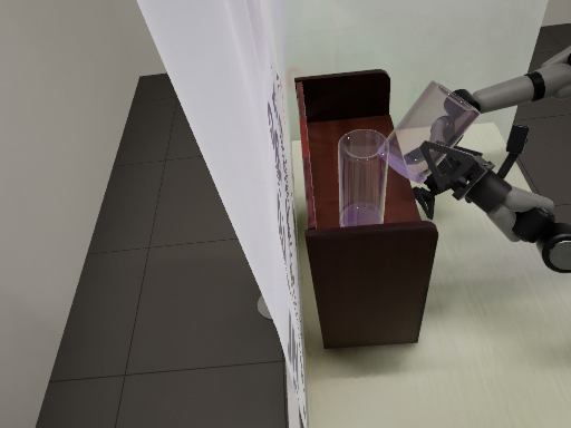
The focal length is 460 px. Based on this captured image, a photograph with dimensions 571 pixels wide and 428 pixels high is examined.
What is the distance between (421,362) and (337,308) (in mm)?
231

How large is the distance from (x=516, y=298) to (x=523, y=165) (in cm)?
146.8

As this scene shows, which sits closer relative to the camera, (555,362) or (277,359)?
(555,362)

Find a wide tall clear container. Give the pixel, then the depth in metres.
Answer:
[444, 106], 0.698 metres

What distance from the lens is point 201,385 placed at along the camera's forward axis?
166.3 cm

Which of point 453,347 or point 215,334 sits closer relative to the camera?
point 453,347

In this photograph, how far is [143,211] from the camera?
7.460ft

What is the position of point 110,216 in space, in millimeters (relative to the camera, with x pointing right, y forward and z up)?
(-869, 2273, -14)

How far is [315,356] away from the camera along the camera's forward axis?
3.013 feet

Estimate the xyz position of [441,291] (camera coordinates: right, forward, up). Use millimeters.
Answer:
(335, 982, -167)

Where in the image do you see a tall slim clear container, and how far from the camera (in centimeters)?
(367, 205), 68.4 centimeters

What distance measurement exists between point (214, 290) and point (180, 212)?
50.8cm

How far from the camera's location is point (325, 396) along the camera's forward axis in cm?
86.5

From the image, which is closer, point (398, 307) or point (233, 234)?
point (398, 307)

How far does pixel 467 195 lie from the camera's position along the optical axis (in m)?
0.73

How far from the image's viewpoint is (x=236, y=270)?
1.98m

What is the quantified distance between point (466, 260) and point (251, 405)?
3.152 ft

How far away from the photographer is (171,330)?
5.979 ft

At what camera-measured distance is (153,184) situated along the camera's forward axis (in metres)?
2.39
